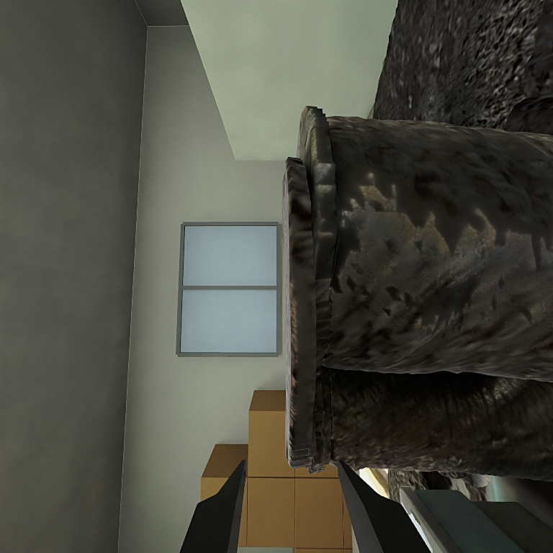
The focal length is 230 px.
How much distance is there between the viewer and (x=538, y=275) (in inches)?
4.74

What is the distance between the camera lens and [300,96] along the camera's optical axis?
3.000 feet

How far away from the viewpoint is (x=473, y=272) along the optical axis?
114mm

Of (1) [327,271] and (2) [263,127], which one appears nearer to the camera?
(1) [327,271]

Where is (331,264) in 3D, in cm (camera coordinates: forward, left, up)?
(11.4, -2.8, 0.6)

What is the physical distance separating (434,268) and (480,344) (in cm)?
7.3

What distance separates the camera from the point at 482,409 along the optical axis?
0.298 meters

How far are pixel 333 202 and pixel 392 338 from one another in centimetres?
7.9

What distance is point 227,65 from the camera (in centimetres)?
78.7

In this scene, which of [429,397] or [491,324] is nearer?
[491,324]

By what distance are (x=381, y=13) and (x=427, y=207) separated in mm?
903

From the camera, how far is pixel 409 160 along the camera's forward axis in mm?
115

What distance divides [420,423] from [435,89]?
1.793 ft

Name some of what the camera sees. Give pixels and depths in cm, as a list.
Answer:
- dark rough cylinder (504, 434): 29.2 cm
- thin speckled disc (295, 336): 8.7 cm

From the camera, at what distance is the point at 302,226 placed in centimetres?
9.7

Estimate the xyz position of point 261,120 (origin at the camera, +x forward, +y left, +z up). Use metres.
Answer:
(1.045, 0.068, 0.715)

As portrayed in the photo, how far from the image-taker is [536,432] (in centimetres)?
29.0

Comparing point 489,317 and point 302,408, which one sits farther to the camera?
point 489,317
